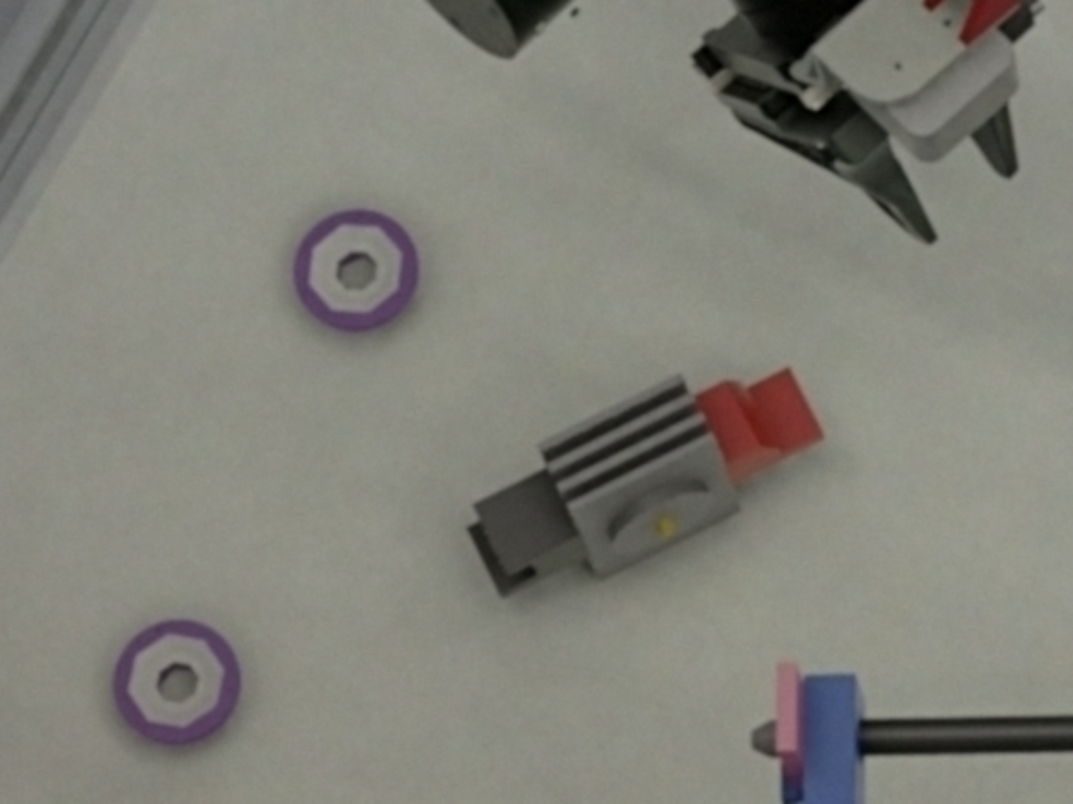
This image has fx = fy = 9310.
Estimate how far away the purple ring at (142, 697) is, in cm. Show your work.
Actual size ≈ 4.2 cm
Edge pixels: (131, 728), (222, 637)
Size in pixels = sqrt((222 - 131)^2 + (728 - 637)^2) = 129 px
Distance from the camera = focal length * actual size / size in pixels = 9310 * 4.2 / 129 = 303.1 cm
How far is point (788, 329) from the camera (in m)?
3.08
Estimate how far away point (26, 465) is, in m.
3.09
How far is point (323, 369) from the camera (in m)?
3.09
